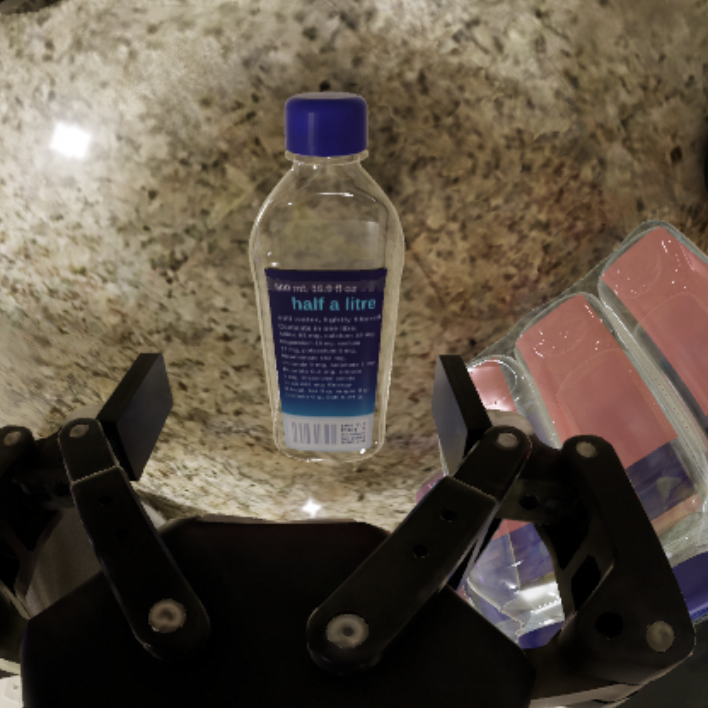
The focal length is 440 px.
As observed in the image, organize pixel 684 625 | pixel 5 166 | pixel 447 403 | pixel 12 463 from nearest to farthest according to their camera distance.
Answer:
pixel 684 625
pixel 12 463
pixel 447 403
pixel 5 166

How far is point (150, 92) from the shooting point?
0.15m

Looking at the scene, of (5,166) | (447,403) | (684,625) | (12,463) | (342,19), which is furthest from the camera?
(5,166)

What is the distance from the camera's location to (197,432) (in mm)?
306

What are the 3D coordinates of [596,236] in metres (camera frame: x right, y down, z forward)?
(0.135, -0.061, 0.209)

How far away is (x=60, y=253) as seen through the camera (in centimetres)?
20.6

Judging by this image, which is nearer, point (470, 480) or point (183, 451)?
point (470, 480)

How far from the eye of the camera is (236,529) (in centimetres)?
7.4

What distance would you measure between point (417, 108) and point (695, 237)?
0.20 m

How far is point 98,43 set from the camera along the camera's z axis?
136mm

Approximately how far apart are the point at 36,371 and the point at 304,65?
28.4 centimetres

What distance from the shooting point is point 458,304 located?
0.776 feet

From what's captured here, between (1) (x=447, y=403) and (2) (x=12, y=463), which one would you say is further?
(1) (x=447, y=403)

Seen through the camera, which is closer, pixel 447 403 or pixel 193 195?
pixel 447 403

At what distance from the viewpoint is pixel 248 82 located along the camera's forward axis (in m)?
0.16

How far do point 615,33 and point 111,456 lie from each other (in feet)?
0.82

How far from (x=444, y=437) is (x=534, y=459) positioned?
0.105 feet

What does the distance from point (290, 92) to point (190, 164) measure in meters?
0.06

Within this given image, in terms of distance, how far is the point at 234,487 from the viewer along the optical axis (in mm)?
355

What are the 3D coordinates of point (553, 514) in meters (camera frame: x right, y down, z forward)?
(0.048, 0.040, 0.093)

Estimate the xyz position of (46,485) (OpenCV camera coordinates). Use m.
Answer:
(-0.074, 0.035, 0.085)

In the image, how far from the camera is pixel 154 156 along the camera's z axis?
175 mm

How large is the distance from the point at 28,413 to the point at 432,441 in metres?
0.34
